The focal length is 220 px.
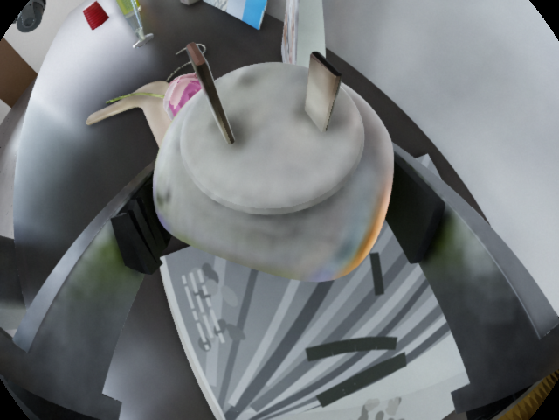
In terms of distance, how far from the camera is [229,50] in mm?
259

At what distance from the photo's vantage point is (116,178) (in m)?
0.21

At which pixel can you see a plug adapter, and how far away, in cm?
[223, 179], 3.6 cm

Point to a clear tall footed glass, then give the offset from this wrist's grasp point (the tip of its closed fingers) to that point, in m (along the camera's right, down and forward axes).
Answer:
[133, 12], offset (-0.253, -0.323, 0.138)

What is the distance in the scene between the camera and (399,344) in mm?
150

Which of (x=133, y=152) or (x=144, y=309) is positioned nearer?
(x=144, y=309)

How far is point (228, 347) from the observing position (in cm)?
15.7

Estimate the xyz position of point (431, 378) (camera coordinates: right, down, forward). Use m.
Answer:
(0.146, 0.161, 0.137)

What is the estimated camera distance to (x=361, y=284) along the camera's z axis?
16.7 cm

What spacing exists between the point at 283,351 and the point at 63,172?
37.2 centimetres

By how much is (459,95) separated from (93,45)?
76.9 centimetres

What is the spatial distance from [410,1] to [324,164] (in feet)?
0.74

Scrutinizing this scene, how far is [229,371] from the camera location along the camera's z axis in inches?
5.93

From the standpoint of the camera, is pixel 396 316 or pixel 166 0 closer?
pixel 396 316

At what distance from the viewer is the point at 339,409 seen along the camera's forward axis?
0.14 meters

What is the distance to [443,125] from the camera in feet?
0.60

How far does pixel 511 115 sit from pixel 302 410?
308 mm

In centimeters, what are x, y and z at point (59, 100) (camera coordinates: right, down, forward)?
(-47.8, -23.8, 27.7)

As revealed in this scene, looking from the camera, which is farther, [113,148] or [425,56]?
[113,148]
